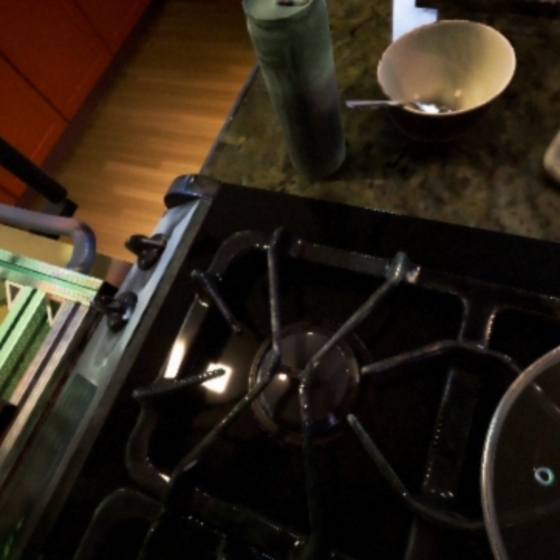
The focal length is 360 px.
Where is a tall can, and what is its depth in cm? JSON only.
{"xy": [303, 104], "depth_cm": 29.0}
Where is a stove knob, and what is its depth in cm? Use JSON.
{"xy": [116, 310], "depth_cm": 36.3}
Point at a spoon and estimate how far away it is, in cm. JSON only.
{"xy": [361, 102], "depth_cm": 26.9}
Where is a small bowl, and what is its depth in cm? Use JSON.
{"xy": [471, 85], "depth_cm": 35.4}
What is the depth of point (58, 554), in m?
0.29
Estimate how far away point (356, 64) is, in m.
0.42
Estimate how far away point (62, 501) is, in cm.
30.6
